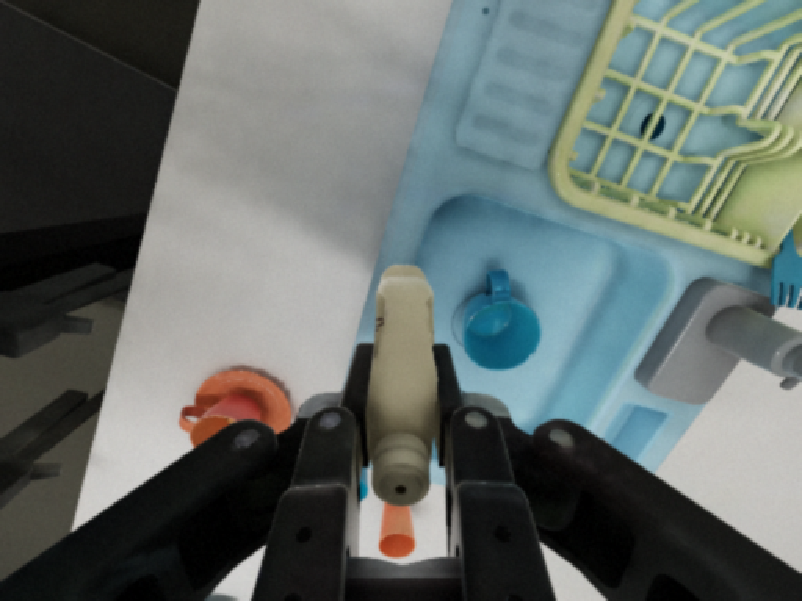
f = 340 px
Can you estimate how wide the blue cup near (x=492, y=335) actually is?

Roughly 5.6 centimeters.

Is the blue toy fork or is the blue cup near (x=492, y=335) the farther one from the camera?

the blue cup

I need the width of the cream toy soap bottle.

roughly 1.9 centimeters

